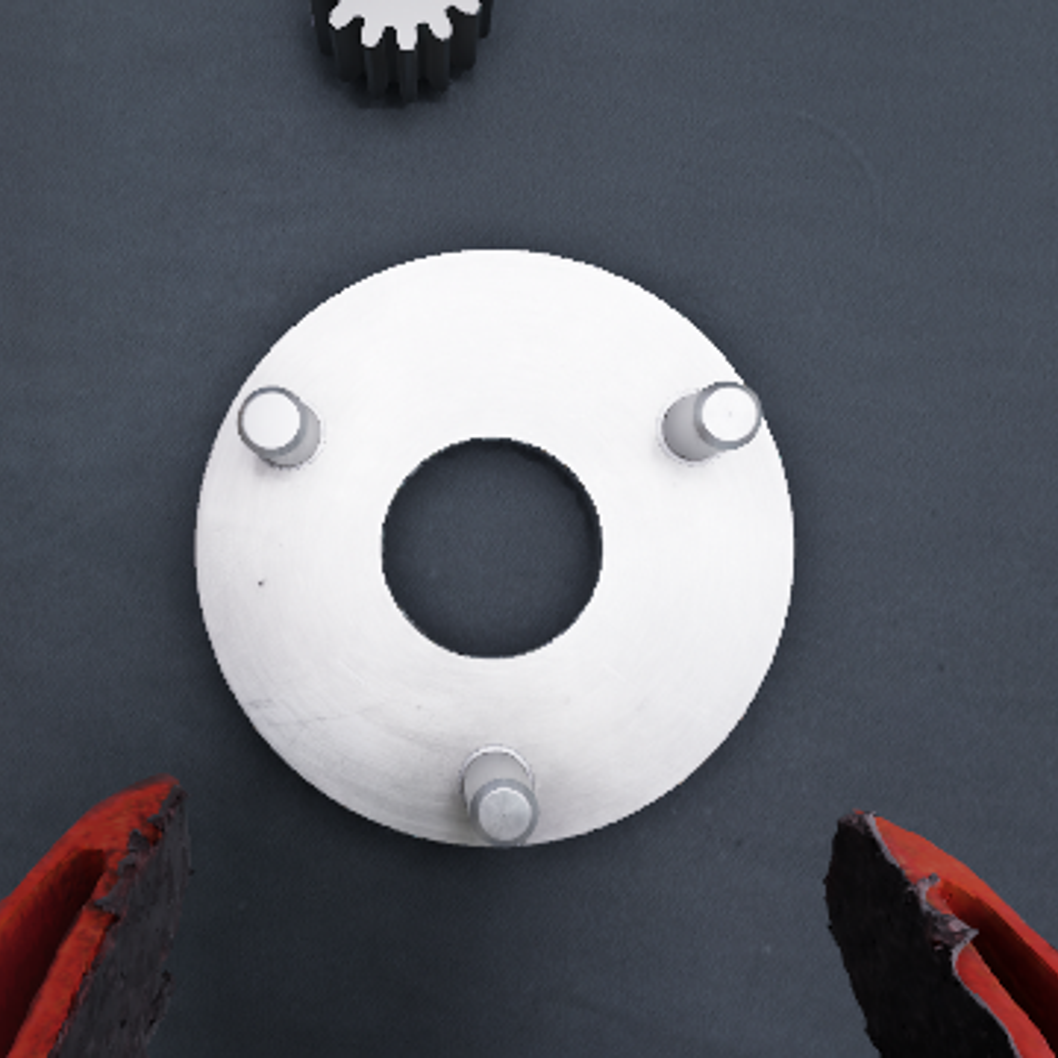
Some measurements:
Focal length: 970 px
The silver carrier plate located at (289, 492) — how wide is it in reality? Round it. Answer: 14 cm or so.
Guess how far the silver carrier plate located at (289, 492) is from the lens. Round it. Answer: 22 cm, roughly.
